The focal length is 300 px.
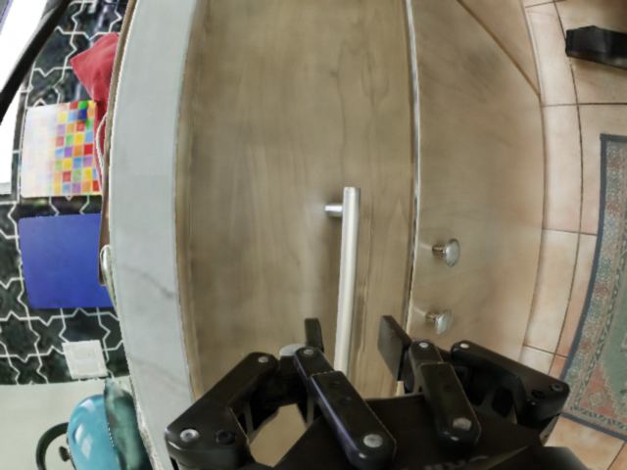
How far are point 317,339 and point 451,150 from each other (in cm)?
27.2

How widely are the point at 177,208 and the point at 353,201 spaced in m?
0.113

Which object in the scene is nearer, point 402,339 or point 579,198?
point 402,339

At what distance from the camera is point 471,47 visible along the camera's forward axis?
335 millimetres

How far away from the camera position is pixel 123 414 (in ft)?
0.593

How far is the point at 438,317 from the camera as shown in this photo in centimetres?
28.5

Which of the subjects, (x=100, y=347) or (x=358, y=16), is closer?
(x=358, y=16)

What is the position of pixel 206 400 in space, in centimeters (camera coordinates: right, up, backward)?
(-3.3, -5.1, -7.9)

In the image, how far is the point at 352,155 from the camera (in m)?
0.225

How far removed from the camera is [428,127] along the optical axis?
0.276 m

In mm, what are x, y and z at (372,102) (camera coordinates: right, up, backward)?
(50, 111, -232)

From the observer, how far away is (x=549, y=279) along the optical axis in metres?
0.650

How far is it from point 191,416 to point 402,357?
0.310 feet

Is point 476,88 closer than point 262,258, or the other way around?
point 262,258

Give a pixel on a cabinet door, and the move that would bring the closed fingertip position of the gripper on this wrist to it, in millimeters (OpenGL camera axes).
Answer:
(467, 77), offset (187, 265, -162)

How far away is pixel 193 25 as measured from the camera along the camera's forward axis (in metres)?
0.160

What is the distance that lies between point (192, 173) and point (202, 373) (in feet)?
0.421

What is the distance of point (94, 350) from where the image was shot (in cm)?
62.2
